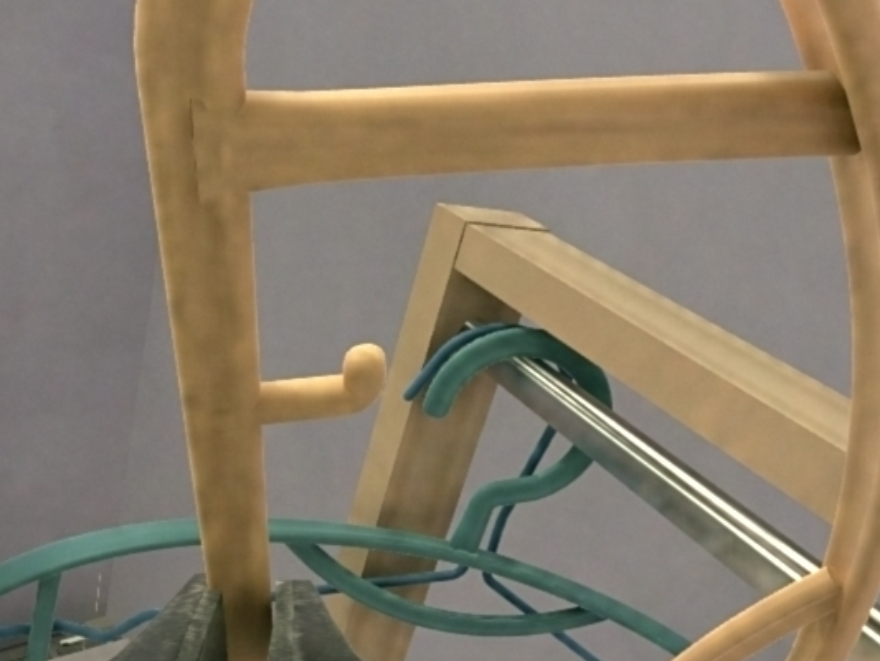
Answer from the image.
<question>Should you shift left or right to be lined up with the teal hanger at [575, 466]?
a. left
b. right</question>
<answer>b</answer>
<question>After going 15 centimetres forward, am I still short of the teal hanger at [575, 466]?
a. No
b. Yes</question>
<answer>a</answer>
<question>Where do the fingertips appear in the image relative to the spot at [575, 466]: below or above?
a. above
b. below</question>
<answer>b</answer>
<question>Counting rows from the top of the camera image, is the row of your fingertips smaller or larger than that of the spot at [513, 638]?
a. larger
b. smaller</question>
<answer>b</answer>
